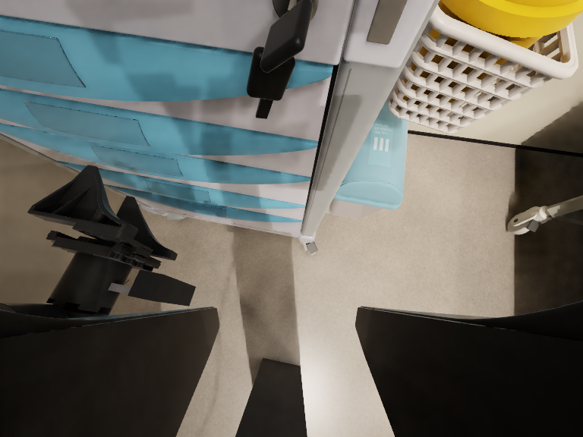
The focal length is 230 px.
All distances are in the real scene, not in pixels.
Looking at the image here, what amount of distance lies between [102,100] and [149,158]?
0.325 feet

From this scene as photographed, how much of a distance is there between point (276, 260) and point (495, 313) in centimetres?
86.7

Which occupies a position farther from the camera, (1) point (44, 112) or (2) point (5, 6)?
(1) point (44, 112)

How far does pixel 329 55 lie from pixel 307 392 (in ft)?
3.21

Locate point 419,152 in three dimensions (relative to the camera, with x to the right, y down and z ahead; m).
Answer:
(0.589, -0.302, 1.035)

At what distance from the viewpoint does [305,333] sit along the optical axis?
0.85m

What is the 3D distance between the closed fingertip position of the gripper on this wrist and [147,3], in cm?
17.7

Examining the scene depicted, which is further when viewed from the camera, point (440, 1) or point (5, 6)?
point (440, 1)

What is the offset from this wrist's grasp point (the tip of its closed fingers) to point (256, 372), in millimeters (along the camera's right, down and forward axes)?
(-126, 515, 712)

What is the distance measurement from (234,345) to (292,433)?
0.44m

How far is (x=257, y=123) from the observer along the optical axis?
0.670 feet

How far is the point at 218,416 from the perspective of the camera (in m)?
0.78

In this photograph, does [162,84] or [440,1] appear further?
[440,1]

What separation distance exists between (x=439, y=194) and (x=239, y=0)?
1.10m

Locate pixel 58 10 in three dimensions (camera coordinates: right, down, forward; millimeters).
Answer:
(-138, -123, 133)

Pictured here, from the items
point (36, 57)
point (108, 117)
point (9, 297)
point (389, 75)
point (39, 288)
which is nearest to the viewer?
point (389, 75)

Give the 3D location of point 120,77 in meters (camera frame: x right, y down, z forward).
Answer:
(-0.122, -0.101, 0.161)

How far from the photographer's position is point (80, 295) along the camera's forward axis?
228 millimetres

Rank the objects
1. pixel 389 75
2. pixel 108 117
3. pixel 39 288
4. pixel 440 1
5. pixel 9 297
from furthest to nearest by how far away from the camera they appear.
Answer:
pixel 39 288
pixel 9 297
pixel 108 117
pixel 440 1
pixel 389 75

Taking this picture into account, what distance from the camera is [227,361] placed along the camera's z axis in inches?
32.44

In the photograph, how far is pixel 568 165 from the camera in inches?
40.13

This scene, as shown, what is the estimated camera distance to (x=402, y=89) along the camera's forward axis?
247 millimetres

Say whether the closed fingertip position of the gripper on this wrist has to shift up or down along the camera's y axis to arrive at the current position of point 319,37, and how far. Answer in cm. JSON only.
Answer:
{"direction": "up", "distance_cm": 14.1}

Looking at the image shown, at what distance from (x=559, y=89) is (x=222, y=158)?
1.14 m

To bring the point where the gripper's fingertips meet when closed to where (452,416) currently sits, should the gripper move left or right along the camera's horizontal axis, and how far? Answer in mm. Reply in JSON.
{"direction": "right", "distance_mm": 34}

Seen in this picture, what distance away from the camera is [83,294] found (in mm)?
230

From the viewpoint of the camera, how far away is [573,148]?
0.99 metres
